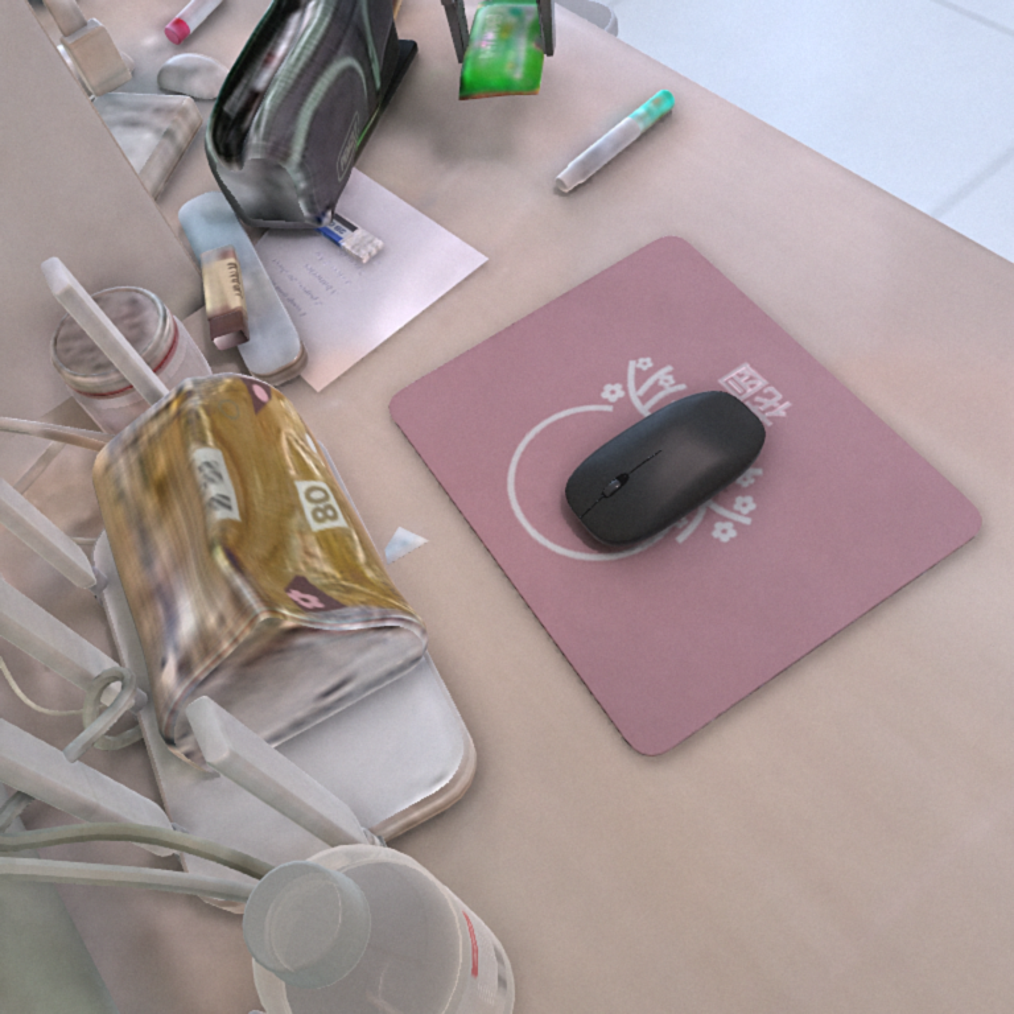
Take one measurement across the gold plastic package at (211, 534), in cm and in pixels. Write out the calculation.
Real size ≈ 17.0 cm
Opposite edges: (143, 413), (317, 723)
Size in pixels = √((317 - 143)² + (723 - 413)²) = 355 px
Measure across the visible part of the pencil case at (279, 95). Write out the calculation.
Real size ≈ 9.9 cm
Opposite edges: (227, 74), (365, 131)
Size in pixels = √((365 - 227)² + (131 - 74)²) = 149 px
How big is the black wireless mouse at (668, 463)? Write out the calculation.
Real size ≈ 10.9 cm
Opposite edges: (581, 522), (749, 410)
Size in pixels = √((749 - 581)² + (522 - 410)²) = 202 px
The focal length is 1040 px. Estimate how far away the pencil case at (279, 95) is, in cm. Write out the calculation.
Distance from the camera = focal length · real size / size in pixels = 1040 · 9.9 / 149 = 69.1 cm
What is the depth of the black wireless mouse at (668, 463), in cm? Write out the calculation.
Distance from the camera = focal length · real size / size in pixels = 1040 · 10.9 / 202 = 56.1 cm
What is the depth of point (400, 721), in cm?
48.3
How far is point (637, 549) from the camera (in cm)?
53.5
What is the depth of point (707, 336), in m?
0.599
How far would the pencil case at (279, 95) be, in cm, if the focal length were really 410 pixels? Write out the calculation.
Distance from the camera = focal length · real size / size in pixels = 410 · 9.9 / 149 = 27.2 cm
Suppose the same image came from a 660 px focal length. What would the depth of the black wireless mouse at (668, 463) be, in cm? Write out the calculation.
Distance from the camera = focal length · real size / size in pixels = 660 · 10.9 / 202 = 35.6 cm
